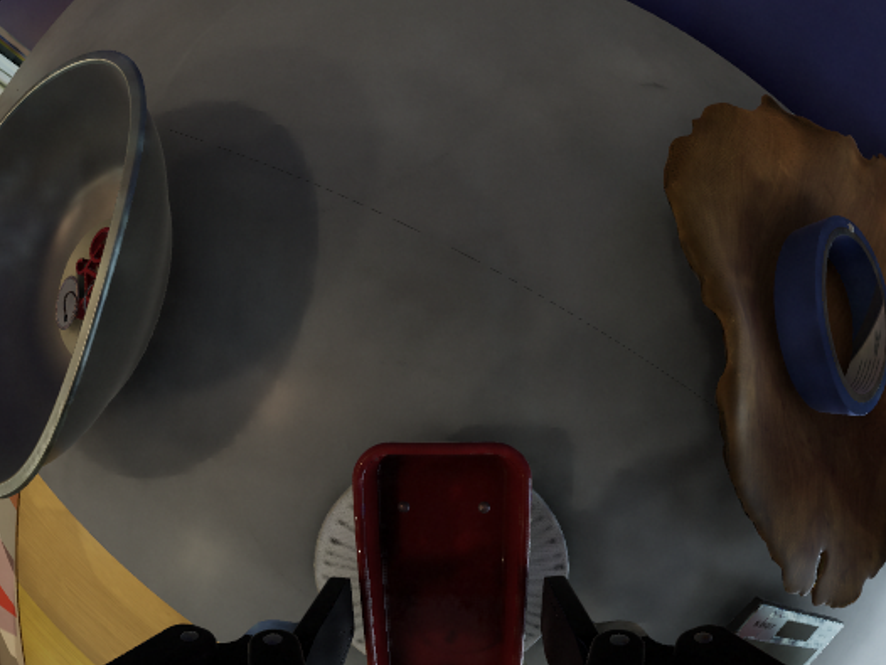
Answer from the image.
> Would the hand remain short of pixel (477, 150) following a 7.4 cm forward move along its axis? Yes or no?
No
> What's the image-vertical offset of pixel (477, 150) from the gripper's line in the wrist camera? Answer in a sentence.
In the wrist camera image, the vertical offset of pixel (477, 150) from the gripper's pointing line is 17.4 cm up.
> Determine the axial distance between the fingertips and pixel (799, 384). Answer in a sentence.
The remaining forward travel before the fingers are even with pixel (799, 384) is 1.6 cm.
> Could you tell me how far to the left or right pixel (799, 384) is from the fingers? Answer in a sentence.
To be in line with pixel (799, 384), the fingertips should slide 15.6 cm right.
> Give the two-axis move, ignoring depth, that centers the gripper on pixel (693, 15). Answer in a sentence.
Pointing the fingers straight at pixel (693, 15) calls for a shift of 15.8 cm right and 31.0 cm up.
